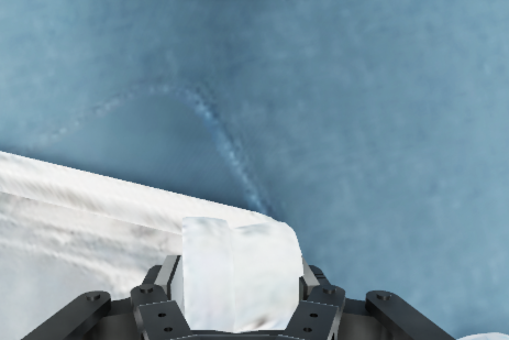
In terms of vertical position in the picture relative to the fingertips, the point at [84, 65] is further up.
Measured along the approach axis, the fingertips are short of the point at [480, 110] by 9.3 cm.
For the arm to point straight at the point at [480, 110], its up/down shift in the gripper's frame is 7.5 cm up.
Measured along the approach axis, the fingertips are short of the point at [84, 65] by 10.4 cm.
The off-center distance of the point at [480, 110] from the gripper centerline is 15.8 cm to the right.
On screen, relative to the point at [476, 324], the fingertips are higher.
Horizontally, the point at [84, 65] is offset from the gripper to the left.
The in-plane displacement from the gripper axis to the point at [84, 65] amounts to 9.7 cm to the left and 10.3 cm up.
